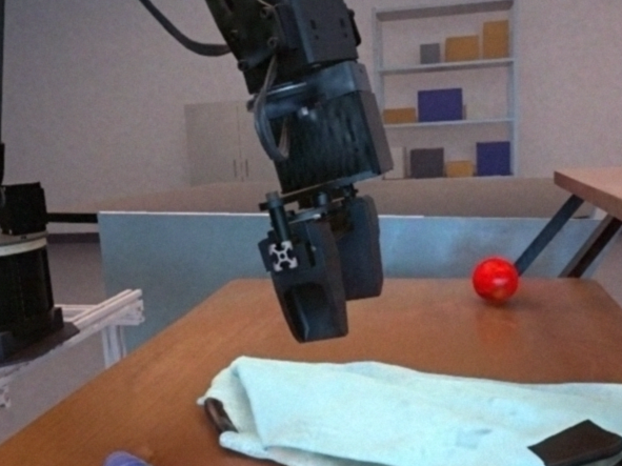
The surface at column 24, row 223 lies at roughly 559 mm from the camera.
The red ball at column 492, row 282 lies at roughly 591 mm from the camera.
The surface at column 353, row 345 lies at roughly 512 mm from the camera.
The surface at column 418, row 399 lies at roughly 357 mm from the camera.
The surface at column 532, row 202 lies at roughly 955 mm from the camera.
